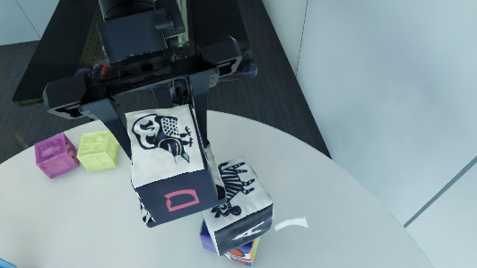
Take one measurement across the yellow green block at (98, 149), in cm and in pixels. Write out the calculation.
Real size ≈ 8.2 cm
Endpoints: (77, 153), (119, 147)
Size in pixels = √((119 − 77)² + (153 − 147)²) = 42 px
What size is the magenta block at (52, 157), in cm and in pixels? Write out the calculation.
Real size ≈ 8.4 cm
Endpoints: (35, 164), (75, 148)
Size in pixels = √((75 − 35)² + (164 − 148)²) = 43 px
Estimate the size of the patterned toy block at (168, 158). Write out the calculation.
Real size ≈ 10.5 cm
Endpoints: (153, 109), (187, 215)
Size in pixels = √((187 − 153)² + (215 − 109)²) = 111 px
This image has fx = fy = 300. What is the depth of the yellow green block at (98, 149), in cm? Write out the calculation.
Depth = focal length × real size / size in pixels = 300 × 8.2 / 42 = 58.6 cm
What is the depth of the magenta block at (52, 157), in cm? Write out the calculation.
Depth = focal length × real size / size in pixels = 300 × 8.4 / 43 = 58.6 cm
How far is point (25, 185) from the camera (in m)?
0.56
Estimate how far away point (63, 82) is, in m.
0.27
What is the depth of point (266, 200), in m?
0.34
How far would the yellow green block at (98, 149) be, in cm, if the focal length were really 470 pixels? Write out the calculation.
Depth = focal length × real size / size in pixels = 470 × 8.2 / 42 = 91.8 cm
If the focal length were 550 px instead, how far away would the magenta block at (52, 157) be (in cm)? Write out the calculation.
Depth = focal length × real size / size in pixels = 550 × 8.4 / 43 = 107.4 cm
